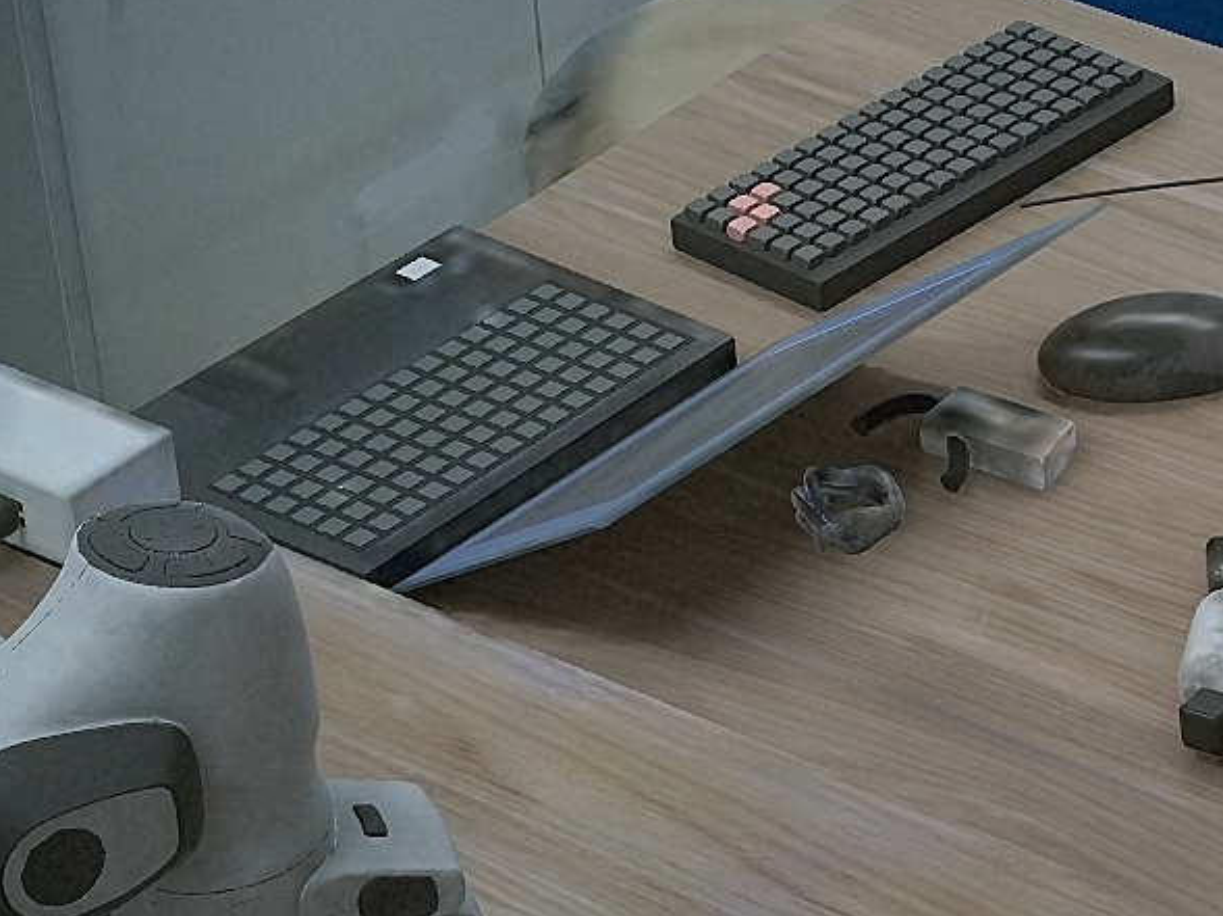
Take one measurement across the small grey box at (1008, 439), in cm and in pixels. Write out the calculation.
True size ≈ 7.6 cm
Endpoints: (926, 413), (1068, 458)
Size in pixels = √((1068 - 926)² + (458 - 413)²) = 149 px
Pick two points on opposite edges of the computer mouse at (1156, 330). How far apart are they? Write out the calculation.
True size ≈ 5.9 cm
Endpoints: (1156, 290), (1156, 402)
Size in pixels = 402 - 290 = 112 px
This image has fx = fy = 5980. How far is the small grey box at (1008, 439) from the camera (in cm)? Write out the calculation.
Depth = focal length · true size / size in pixels = 5980 · 7.6 / 149 = 305.0 cm
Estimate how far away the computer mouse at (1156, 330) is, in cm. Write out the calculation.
Depth = focal length · true size / size in pixels = 5980 · 5.9 / 112 = 315.0 cm
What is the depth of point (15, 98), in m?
3.986
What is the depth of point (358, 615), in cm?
277.8
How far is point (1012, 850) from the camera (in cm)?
259.6
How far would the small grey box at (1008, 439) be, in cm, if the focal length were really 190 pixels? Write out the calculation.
Depth = focal length · true size / size in pixels = 190 · 7.6 / 149 = 9.7 cm
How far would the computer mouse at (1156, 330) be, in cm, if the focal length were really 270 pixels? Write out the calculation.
Depth = focal length · true size / size in pixels = 270 · 5.9 / 112 = 14.2 cm
